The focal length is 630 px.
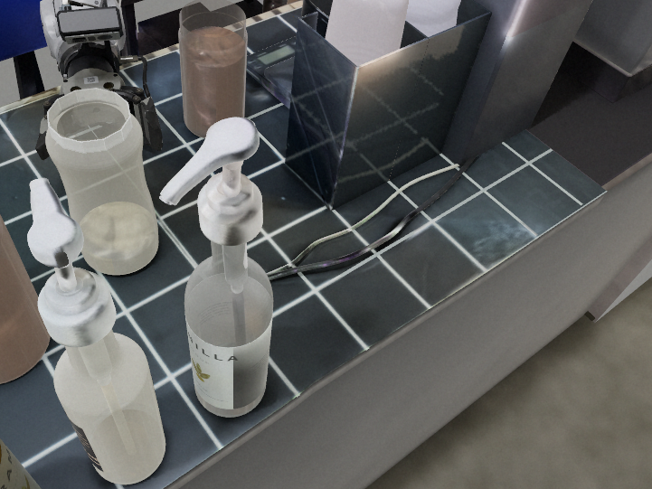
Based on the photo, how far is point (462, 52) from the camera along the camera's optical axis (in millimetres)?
770

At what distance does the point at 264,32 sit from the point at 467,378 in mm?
843

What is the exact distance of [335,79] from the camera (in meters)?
0.695

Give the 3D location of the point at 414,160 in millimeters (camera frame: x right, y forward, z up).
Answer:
(123, 886, 117)

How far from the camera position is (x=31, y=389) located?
0.633 meters

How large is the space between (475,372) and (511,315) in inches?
10.42

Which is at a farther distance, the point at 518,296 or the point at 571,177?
the point at 518,296

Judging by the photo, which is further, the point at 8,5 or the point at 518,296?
the point at 8,5

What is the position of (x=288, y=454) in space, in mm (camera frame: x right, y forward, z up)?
(-52, 846, -286)

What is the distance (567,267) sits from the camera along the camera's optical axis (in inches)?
48.02

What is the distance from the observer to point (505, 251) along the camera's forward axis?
32.49 inches

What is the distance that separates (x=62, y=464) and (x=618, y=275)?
166.3 cm

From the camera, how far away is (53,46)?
0.809 metres

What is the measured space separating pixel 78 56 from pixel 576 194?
2.274 ft

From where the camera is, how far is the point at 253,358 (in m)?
0.548

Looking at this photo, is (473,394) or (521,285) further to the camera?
(473,394)

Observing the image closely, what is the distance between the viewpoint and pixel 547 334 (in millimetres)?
1768
